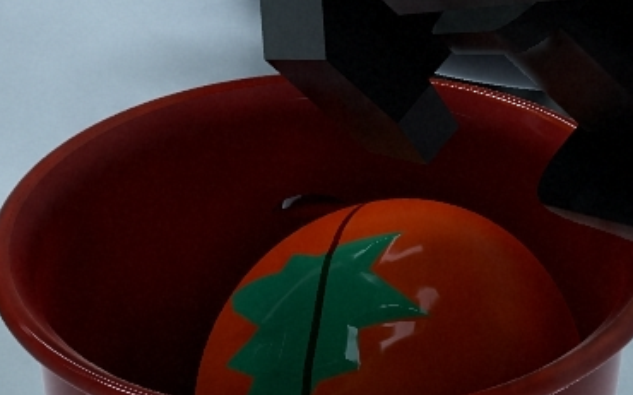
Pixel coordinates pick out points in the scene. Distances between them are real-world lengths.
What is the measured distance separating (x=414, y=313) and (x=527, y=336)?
0.016m

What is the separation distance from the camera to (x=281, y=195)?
0.248 m

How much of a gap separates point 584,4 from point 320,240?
3.91 inches

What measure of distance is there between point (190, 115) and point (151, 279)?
0.090 feet

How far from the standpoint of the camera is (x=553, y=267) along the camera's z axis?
23.3 cm

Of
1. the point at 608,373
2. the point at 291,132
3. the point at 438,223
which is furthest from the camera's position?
the point at 291,132

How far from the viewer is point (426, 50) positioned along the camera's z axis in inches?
7.82

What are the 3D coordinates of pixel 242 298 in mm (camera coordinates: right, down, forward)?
(-11, 15, 224)

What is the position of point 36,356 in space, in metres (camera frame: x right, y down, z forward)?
(-0.033, 0.019, 0.180)

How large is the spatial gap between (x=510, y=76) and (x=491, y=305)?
8.19 inches

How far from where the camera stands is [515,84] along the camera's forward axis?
0.412 metres

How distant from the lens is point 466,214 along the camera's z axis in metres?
0.221

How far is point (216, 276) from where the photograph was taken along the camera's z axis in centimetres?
25.1

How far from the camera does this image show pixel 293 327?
0.698ft

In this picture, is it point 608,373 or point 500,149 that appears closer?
point 608,373

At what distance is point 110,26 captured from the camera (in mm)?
464

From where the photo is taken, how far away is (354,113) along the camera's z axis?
17.9cm

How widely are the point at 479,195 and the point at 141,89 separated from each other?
20.3 cm

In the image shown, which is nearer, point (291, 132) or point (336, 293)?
point (336, 293)

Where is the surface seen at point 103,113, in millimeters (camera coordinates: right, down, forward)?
(-58, -23, 414)

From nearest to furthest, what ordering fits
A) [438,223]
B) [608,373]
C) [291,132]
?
1. [608,373]
2. [438,223]
3. [291,132]

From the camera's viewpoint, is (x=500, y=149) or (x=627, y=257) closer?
(x=627, y=257)

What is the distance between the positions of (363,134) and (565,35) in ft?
0.197
